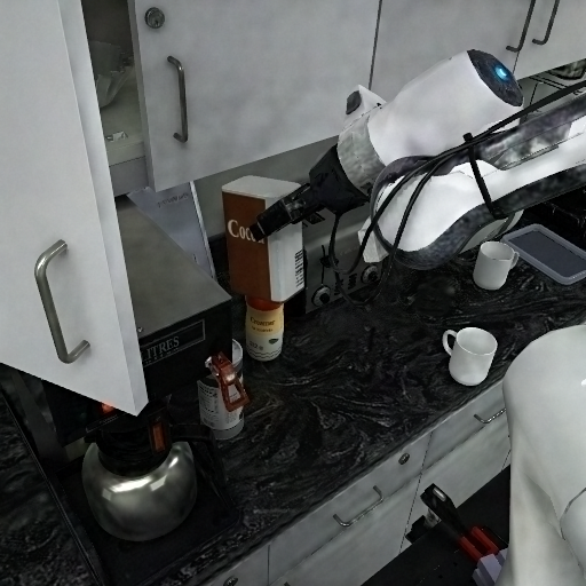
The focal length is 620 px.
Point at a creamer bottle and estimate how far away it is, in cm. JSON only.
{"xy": [258, 345], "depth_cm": 121.6}
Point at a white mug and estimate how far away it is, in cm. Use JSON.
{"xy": [470, 369], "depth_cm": 118.5}
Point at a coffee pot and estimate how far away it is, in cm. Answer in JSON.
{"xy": [127, 493], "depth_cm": 86.9}
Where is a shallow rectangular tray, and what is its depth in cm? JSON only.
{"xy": [564, 254], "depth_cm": 158.6}
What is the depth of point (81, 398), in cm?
64.6
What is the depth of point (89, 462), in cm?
90.0
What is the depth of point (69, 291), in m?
0.485
